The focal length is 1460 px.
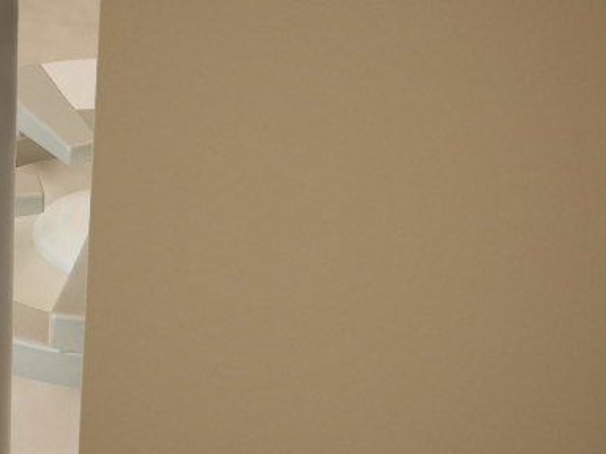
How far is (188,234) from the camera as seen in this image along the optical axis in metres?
0.197

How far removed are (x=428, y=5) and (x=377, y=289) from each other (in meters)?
0.043

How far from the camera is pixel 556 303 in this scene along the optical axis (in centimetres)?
20.8

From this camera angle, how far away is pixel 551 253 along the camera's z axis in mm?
203

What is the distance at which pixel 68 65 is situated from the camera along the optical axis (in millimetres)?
502

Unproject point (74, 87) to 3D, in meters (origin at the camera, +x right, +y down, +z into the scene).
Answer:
(-0.076, -0.047, 0.488)

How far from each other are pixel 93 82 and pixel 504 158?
0.316m

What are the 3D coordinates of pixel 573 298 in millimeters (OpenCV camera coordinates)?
(38, 10, 207)

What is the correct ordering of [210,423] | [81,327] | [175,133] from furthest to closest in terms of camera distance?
1. [81,327]
2. [210,423]
3. [175,133]

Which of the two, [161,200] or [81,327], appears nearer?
[161,200]

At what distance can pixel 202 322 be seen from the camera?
0.204 meters

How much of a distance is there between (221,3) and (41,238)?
22.5 cm

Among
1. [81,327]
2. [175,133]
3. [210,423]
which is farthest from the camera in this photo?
[81,327]

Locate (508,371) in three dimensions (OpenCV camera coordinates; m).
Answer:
(0.030, 0.021, 0.213)

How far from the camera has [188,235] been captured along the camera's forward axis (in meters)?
0.197

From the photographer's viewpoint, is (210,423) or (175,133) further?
(210,423)

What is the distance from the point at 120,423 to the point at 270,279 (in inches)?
1.28

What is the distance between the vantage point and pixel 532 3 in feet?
0.601

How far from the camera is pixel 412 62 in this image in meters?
0.186

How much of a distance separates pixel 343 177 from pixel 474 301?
28 mm

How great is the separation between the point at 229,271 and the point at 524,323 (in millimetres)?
43

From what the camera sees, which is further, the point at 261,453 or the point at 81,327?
the point at 81,327

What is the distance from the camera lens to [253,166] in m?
0.192
